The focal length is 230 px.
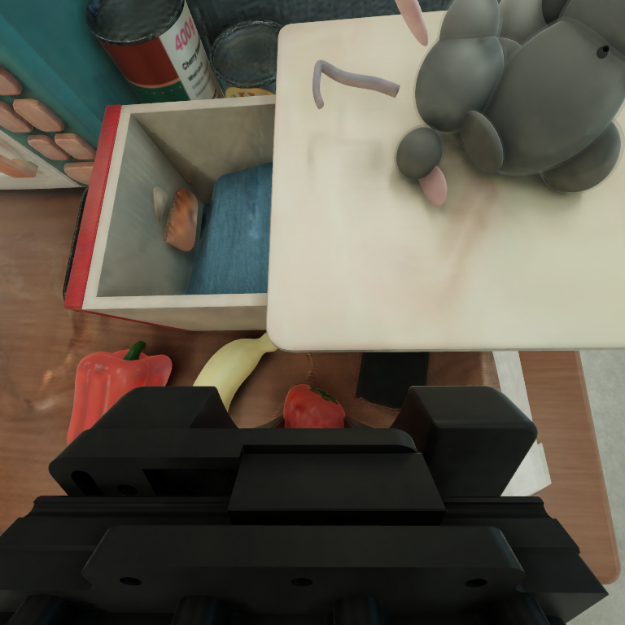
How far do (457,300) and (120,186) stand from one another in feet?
0.535

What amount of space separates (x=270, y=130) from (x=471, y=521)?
17.5 centimetres

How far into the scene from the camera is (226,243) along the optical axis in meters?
0.151

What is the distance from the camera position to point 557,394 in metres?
0.163

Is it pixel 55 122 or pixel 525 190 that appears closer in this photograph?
pixel 525 190

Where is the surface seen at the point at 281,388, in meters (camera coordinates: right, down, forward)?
(-0.024, 0.058, 0.173)

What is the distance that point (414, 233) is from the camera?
8.3 cm

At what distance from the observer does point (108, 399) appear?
13.7 cm

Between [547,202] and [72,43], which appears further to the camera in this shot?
[72,43]

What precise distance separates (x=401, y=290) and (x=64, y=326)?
267 mm

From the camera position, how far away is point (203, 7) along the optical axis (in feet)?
0.583

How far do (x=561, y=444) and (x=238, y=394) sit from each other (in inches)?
9.12

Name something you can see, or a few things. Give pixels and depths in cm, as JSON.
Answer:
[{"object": "drawer", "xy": [166, 196], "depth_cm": 14.6}]

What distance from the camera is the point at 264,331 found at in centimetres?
18.3

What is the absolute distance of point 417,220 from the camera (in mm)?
83

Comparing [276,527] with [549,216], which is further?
[549,216]

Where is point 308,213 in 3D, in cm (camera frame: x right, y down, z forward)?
(-0.2, -3.8, 8.6)

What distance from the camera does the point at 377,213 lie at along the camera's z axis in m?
0.085
